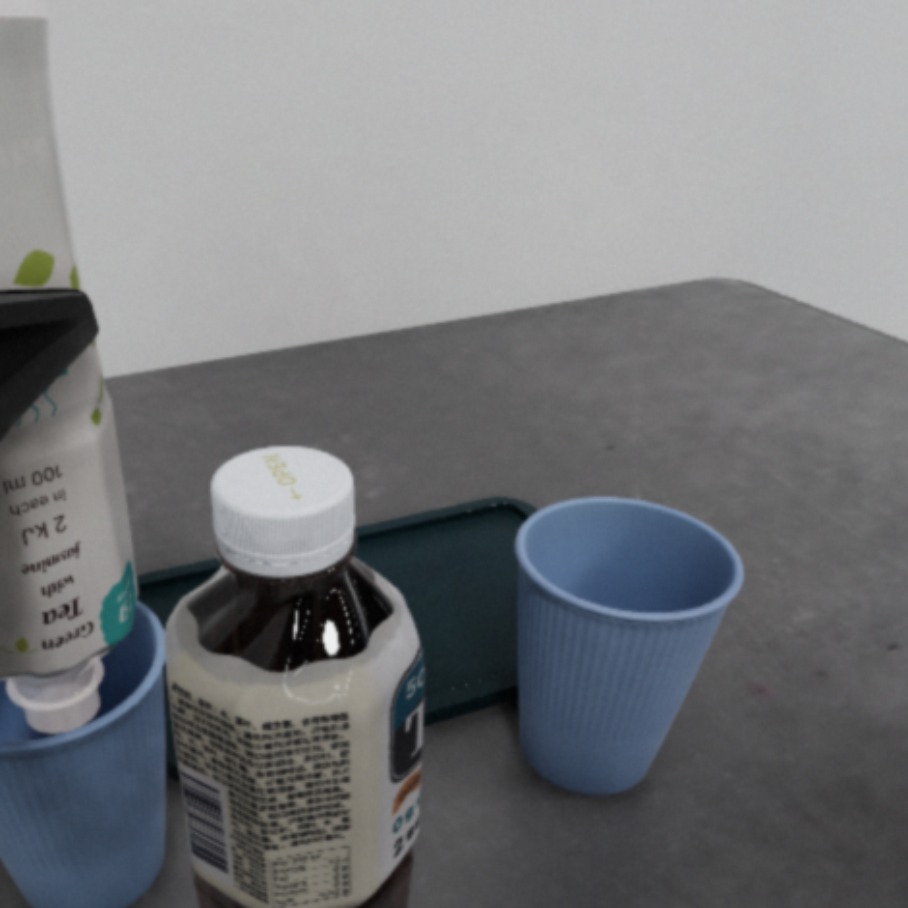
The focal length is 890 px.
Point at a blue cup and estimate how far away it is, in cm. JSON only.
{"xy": [613, 623], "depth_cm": 31.6}
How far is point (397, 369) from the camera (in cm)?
76.9
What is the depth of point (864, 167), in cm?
97.1
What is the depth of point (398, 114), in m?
0.74
